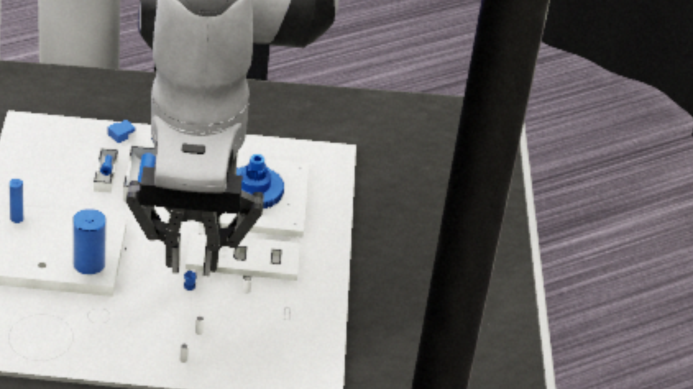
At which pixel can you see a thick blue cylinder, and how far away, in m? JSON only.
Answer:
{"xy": [94, 233], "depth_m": 1.734}

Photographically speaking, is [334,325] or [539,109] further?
[539,109]

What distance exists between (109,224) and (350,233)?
250 millimetres

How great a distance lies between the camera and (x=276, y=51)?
10.994 feet

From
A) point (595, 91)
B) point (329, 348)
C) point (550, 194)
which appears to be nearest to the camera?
point (329, 348)

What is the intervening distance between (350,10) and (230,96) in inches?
74.68

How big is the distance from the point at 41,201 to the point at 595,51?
1732 mm

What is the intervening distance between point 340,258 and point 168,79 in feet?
1.139

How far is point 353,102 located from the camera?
6.726 feet

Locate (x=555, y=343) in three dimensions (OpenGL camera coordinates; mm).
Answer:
(327, -234, -2849)

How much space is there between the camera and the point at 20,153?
6.293 ft

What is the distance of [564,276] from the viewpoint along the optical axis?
296.8cm

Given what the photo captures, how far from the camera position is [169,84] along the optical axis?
1585 mm

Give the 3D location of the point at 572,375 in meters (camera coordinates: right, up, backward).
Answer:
(0.347, -0.278, -2.802)

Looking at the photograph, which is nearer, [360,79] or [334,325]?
[334,325]

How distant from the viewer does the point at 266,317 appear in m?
1.770

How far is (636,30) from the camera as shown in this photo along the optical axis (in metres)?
3.308

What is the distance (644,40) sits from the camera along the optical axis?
3.314m
